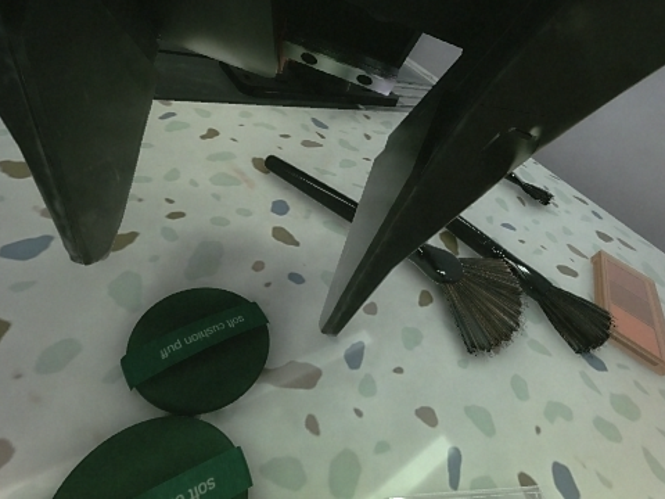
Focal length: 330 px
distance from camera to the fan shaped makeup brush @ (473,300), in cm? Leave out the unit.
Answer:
18.8
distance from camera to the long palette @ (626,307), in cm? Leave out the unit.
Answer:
23.0
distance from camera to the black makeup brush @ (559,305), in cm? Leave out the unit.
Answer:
20.5
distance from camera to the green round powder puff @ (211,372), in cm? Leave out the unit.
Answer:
12.1
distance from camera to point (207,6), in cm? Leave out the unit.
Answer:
8.9
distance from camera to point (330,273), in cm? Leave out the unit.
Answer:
18.2
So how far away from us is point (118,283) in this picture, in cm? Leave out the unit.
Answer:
14.1
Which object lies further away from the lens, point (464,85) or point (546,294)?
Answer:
point (546,294)
